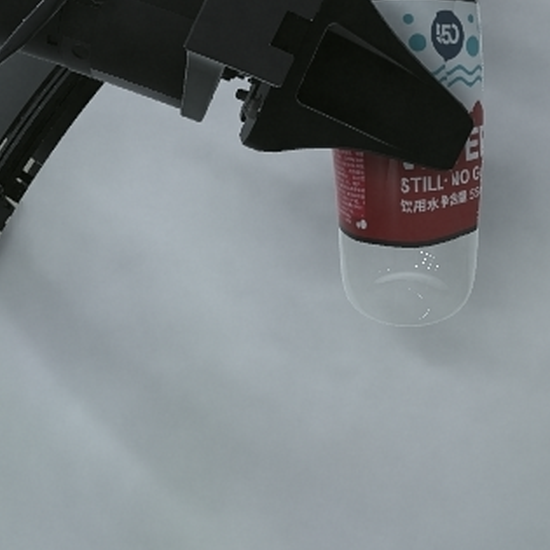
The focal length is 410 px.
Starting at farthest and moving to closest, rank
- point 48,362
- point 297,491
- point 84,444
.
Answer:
1. point 48,362
2. point 84,444
3. point 297,491

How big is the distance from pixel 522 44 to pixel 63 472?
516 millimetres

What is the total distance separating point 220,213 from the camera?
0.948ft

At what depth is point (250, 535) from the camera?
222 mm

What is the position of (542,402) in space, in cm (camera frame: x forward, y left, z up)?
(19.7, -15.5, -8.0)

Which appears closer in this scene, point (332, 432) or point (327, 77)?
point (327, 77)

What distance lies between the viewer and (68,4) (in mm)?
89

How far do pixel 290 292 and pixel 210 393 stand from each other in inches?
3.32

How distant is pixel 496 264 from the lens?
226 mm

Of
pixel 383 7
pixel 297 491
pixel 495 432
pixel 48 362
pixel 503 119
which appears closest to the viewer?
pixel 383 7

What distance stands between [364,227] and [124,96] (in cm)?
32.2

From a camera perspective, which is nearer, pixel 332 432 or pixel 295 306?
pixel 332 432

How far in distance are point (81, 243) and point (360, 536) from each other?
302 mm

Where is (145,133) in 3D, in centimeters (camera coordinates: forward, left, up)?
(33.5, 11.7, 12.3)

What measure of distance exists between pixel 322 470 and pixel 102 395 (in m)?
0.165

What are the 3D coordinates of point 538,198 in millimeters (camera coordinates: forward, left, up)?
(228, -176, 48)

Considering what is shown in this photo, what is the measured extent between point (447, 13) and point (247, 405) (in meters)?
0.231

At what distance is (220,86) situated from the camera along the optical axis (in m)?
0.327

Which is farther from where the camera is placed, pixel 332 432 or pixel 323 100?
pixel 332 432

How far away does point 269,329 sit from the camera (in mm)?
256

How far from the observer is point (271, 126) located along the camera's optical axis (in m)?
0.095

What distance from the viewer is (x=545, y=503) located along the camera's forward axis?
178 millimetres

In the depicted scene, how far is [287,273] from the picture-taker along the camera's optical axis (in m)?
0.263
